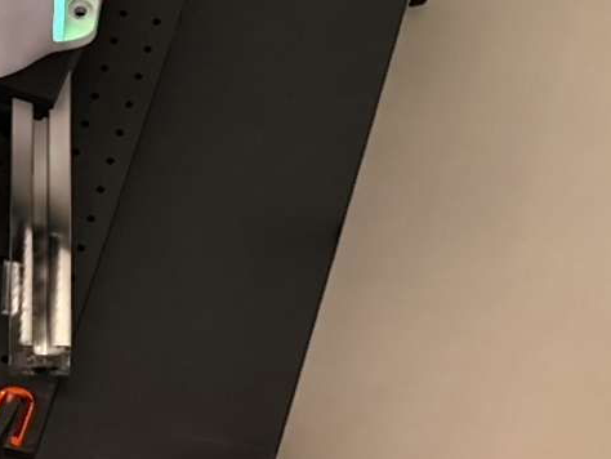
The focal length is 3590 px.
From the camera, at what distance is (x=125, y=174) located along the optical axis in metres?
2.458

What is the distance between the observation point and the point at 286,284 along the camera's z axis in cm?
243.7

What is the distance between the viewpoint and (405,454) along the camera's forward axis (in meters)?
3.023

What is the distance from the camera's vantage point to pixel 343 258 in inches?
122.92

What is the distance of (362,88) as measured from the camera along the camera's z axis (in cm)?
253.0

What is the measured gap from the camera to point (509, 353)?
3.085 metres

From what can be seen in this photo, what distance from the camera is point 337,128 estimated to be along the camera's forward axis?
8.233 ft

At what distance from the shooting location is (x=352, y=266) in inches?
122.79

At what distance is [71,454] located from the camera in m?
2.352
